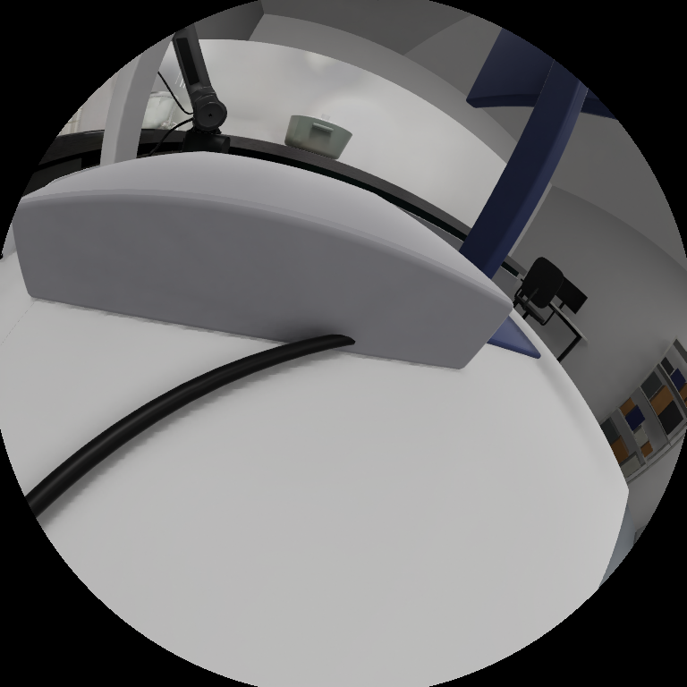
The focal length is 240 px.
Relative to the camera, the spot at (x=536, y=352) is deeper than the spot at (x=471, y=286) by 5.2 inches.
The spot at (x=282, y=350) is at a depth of 3.3 inches.
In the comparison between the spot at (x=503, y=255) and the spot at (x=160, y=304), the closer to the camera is the spot at (x=160, y=304).
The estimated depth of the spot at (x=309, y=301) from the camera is 3.5 inches.
